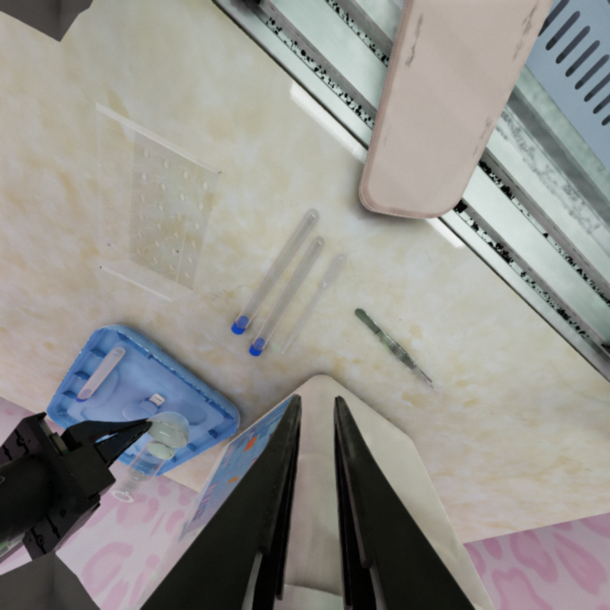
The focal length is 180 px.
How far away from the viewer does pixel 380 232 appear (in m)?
0.168

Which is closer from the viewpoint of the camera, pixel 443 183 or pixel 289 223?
pixel 443 183

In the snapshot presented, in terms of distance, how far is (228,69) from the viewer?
137mm

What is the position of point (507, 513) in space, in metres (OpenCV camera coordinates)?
(0.359, 0.370, 0.322)

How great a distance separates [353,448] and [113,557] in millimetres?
638

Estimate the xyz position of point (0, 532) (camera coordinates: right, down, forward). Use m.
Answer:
(-0.211, 0.158, 0.126)

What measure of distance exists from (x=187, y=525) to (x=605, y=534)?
2.298 ft

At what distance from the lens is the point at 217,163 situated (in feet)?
0.531

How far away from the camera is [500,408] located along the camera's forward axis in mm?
232

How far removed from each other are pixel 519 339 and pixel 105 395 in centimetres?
59.1

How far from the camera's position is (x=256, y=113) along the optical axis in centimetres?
14.5

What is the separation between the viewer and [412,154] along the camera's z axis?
119mm

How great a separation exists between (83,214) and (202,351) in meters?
0.197

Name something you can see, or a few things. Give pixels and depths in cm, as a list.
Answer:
- clear plastic rack (149, 154): 13.6 cm
- plastic dropper (330, 279): 17.8 cm
- white porcelain dish (169, 423): 23.6 cm
- test tube (296, 284): 18.3 cm
- pink pencil case (453, 88): 10.4 cm

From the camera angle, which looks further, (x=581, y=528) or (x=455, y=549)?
(x=581, y=528)

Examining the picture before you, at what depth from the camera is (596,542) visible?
1.062 feet

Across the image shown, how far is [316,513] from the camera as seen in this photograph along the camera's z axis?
0.112 metres

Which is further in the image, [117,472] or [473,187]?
[117,472]
